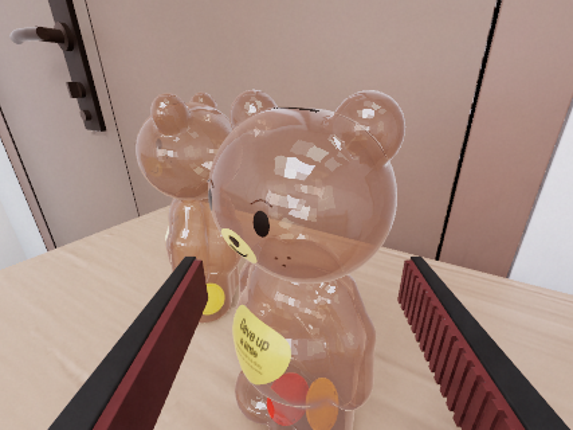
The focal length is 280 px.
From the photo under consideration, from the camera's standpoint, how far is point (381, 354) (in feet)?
0.684

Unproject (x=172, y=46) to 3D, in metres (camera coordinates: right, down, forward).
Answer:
(-0.177, -0.263, 0.449)

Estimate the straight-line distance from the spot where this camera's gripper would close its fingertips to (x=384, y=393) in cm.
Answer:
12.0

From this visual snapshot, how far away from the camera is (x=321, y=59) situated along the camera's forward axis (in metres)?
0.329

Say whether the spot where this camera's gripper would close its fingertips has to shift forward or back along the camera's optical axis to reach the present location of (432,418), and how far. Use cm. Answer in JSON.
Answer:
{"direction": "forward", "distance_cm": 3.3}

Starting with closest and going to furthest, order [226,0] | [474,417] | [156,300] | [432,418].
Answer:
1. [474,417]
2. [156,300]
3. [432,418]
4. [226,0]

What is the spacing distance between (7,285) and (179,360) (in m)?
0.317

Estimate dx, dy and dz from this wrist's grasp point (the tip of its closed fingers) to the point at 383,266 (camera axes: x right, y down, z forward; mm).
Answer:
(101, 35, 178)

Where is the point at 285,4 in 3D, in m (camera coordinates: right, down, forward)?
(-0.001, -0.246, 0.330)

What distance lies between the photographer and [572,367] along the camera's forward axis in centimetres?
19.3

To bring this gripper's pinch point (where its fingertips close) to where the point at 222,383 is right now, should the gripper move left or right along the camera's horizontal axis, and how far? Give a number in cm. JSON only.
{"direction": "left", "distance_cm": 5.1}

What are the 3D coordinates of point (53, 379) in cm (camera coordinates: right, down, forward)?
(-15.9, 11.2, 19.9)

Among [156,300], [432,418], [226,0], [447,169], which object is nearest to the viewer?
[156,300]

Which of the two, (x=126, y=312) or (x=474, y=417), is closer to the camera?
(x=474, y=417)

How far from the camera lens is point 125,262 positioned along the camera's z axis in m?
0.330

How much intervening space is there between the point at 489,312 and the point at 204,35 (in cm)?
48.3

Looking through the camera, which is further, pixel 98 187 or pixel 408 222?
pixel 98 187

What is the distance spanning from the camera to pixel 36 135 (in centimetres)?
85.6

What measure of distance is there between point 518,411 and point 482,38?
30.1cm

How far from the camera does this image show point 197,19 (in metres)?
0.405

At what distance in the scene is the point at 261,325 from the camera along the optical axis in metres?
0.126

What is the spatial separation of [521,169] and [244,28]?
35.9 centimetres

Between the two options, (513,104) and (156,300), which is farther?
(513,104)

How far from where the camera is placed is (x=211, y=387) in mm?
190

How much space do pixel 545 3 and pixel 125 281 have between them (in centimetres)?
44.8

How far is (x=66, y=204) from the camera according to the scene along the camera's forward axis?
0.926m

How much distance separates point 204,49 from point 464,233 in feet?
1.400
